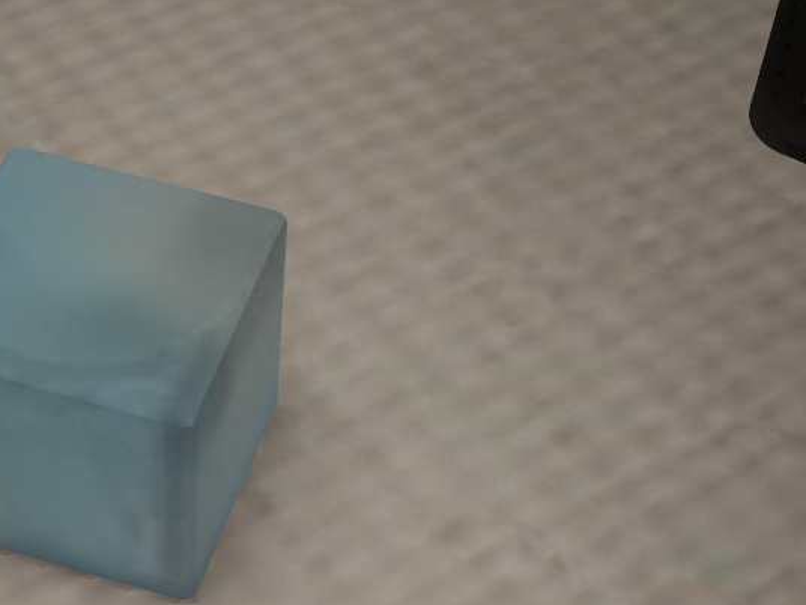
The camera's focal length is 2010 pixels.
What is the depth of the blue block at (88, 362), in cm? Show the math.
True span ≈ 6.9 cm
Endpoints: (33, 558), (141, 176)
Span in the image = √((141 - 33)² + (558 - 176)²) = 397 px
Distance from the camera = focal length · true span / span in the image = 2010 · 6.9 / 397 = 34.9 cm
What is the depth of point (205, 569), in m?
0.352
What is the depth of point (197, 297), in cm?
33.0
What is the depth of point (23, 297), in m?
0.328
